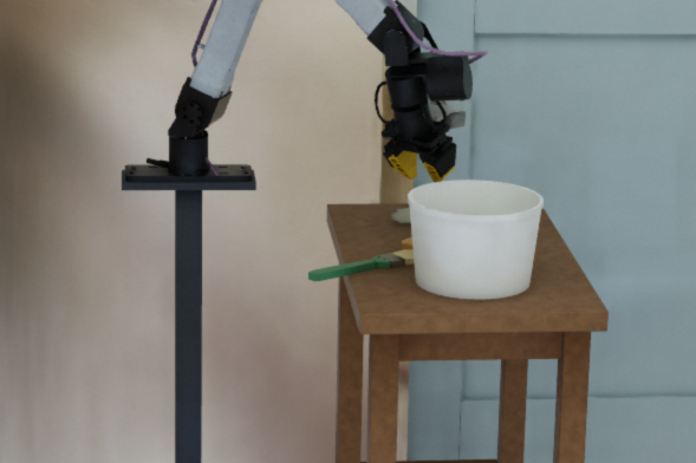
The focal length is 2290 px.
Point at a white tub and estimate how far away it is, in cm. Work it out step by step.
Pixel: (454, 258)
Edge pixels: (412, 239), (536, 239)
Apparent size = 536 - 412 = 124 px
Physical size ≈ 18.1 cm
Depth = focal length × physical size / apparent size = 2290 × 18.1 / 124 = 334.3 cm
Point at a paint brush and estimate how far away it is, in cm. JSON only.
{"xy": [383, 262], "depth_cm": 345.8}
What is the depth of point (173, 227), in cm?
408.8
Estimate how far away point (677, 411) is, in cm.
436.3
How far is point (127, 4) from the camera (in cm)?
397.0
